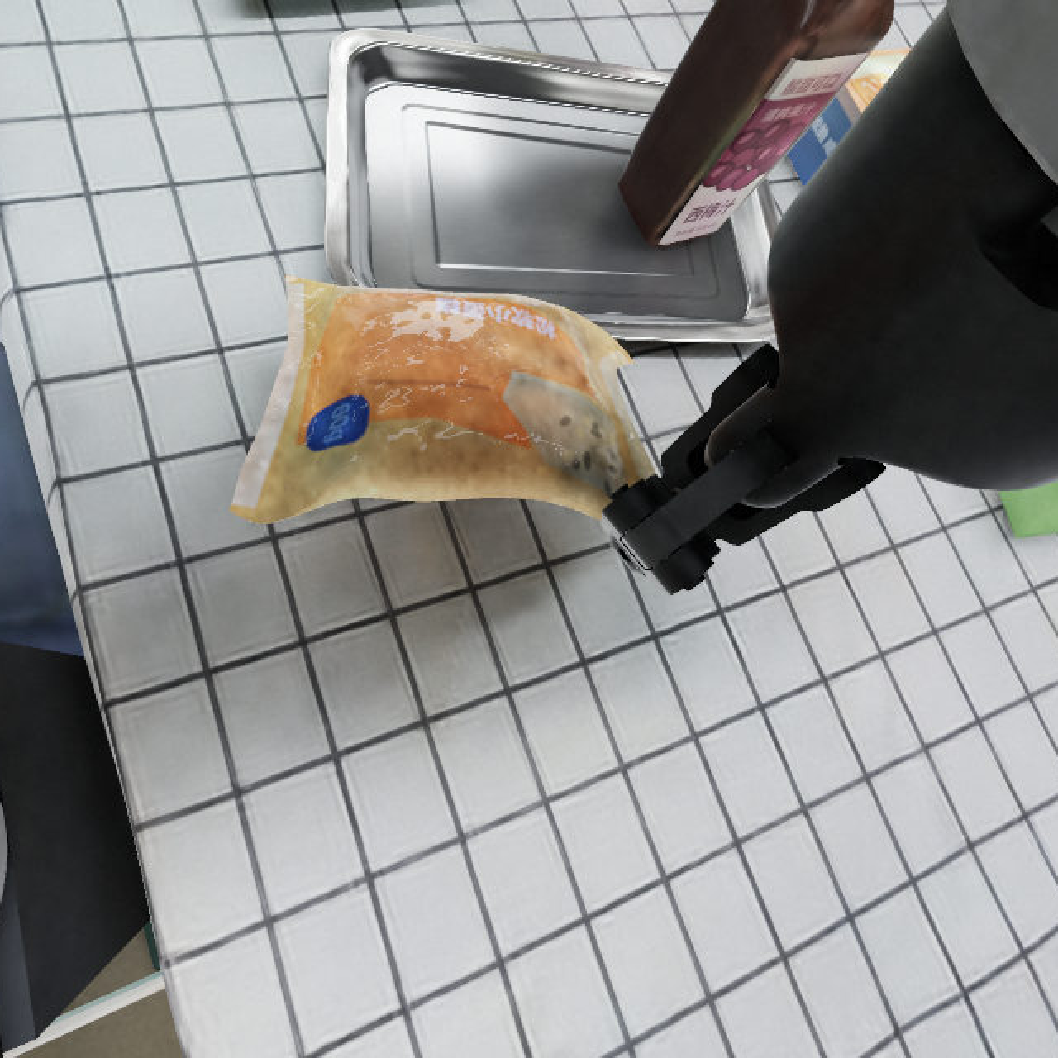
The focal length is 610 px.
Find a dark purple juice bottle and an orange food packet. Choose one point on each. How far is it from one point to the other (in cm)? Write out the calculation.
Dark purple juice bottle: at (738, 106), depth ≈ 26.3 cm
Orange food packet: at (422, 376), depth ≈ 21.1 cm
Gap across the image ≈ 18.5 cm
Depth gap = 26.3 − 21.1 = 5.2 cm
Total distance = √(gap across the image² + depth gap²) = √(18.5² + 5.2²) = 19.2 cm
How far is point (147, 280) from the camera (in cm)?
28.5
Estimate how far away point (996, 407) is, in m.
0.09
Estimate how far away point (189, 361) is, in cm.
27.8
